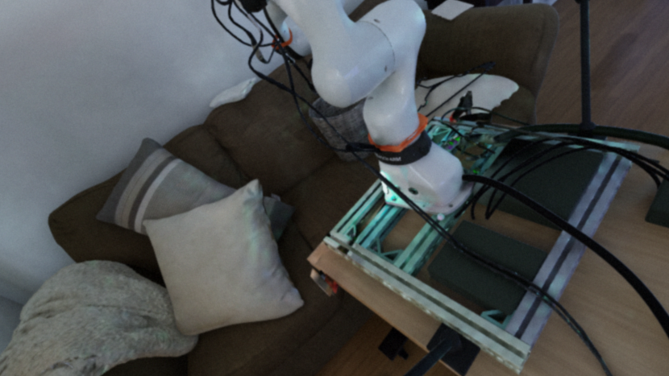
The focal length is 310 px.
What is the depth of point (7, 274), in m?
1.253
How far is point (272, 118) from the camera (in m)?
1.333
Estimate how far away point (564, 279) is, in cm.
49.5
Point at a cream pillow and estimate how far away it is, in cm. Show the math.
Location: (233, 261)
Opposite edges: (200, 206), (243, 322)
Span in pixels = sqrt((243 - 200)**2 + (322 - 206)**2) = 124 px
True span ~ 39.9 cm
Distance = focal length * true span / span in pixels = 310 * 39.9 / 124 = 99.8 cm
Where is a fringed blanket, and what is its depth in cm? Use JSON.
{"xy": [110, 305], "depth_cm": 95.4}
